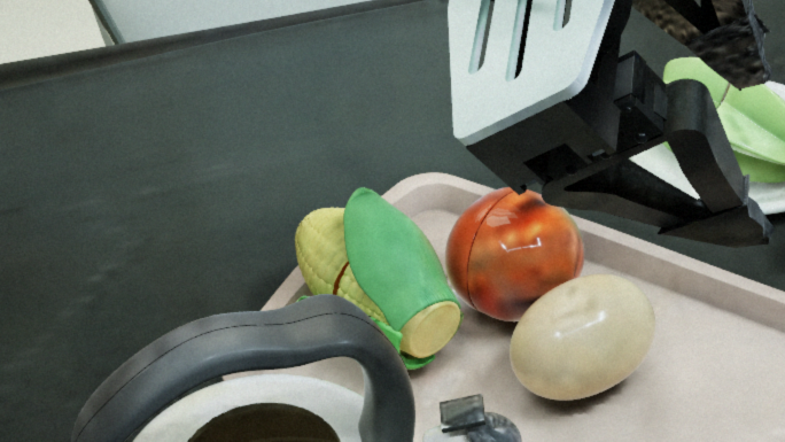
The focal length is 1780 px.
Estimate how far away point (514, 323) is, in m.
0.698
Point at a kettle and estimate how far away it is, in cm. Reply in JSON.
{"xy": [394, 402], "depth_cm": 53.9}
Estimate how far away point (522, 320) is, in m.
0.651
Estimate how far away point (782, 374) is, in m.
0.678
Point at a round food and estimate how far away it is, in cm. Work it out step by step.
Location: (565, 350)
Opposite edges: (514, 371), (650, 303)
Apparent size = sqrt((650 - 514)^2 + (371 - 303)^2) = 152 px
Actual size ≈ 5.7 cm
Distance from the camera = focal length * actual size / apparent size = 1780 * 5.7 / 152 = 66.8 cm
